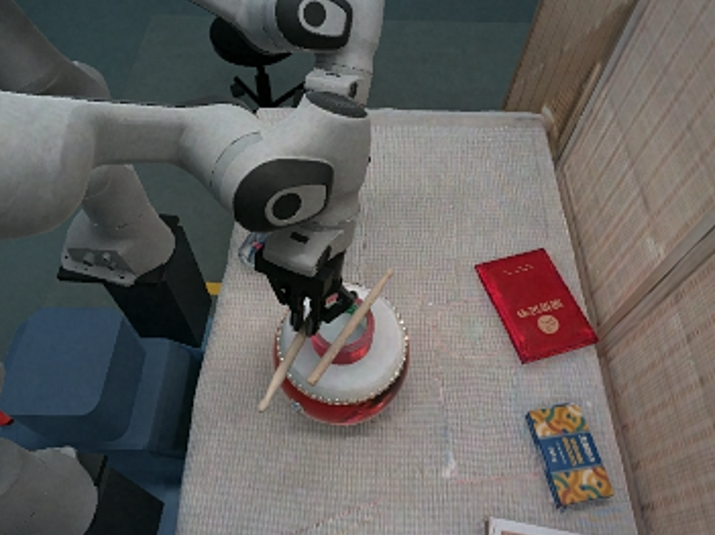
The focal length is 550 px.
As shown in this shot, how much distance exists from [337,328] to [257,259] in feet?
1.024

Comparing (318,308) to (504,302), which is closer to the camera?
(318,308)

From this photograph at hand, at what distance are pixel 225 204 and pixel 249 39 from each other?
1.288ft

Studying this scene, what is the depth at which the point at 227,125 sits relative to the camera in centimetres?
55.6

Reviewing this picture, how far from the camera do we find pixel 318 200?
1.843 feet

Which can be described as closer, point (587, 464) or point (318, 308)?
point (318, 308)

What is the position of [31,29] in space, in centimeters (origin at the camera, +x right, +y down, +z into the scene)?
(-42.9, -31.3, 70.5)

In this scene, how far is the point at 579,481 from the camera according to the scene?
89.1 cm

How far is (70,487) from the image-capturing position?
0.819 meters

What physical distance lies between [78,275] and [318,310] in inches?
24.28

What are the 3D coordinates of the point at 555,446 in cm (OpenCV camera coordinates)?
(32.7, 29.6, 92.1)

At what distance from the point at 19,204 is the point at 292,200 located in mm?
237

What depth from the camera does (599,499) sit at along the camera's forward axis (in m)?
0.890

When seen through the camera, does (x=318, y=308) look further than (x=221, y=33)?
No

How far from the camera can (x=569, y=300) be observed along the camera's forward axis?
1.084 meters

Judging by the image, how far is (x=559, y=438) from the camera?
0.928m

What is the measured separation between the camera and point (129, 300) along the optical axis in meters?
1.186
